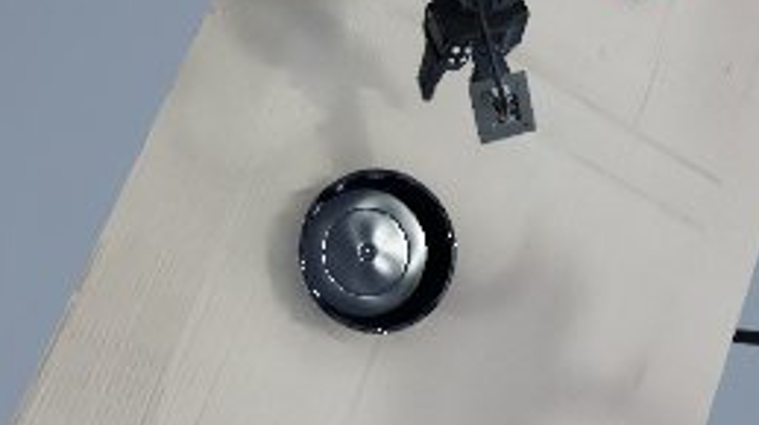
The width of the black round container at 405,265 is 5.6 inches.
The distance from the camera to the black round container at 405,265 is 25.1 inches.
